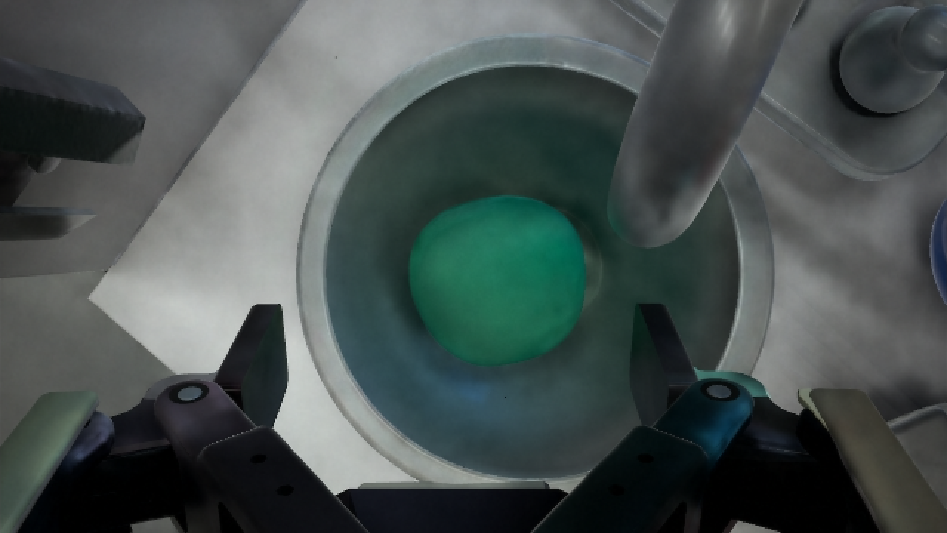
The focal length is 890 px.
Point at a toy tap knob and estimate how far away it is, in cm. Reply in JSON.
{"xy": [901, 40], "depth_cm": 22.9}
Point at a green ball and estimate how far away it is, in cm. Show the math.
Pixel: (505, 282)
Edge pixels: (411, 295), (585, 266)
Size in the image = sqrt((585 - 411)^2 + (295 - 266)^2) = 176 px
Real size: about 6.5 cm
Depth = focal length * real size / size in the image = 890 * 6.5 / 176 = 32.9 cm
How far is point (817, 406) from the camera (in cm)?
15.0
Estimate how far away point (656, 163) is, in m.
0.156
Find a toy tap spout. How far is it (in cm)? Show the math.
Pixel: (706, 46)
Edge pixels: (640, 87), (741, 133)
Size in the image = sqrt((741 - 640)^2 + (133 - 87)^2) = 111 px
Real size: about 1.9 cm
Depth = focal length * real size / size in the image = 890 * 1.9 / 111 = 15.2 cm
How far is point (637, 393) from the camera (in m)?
0.196
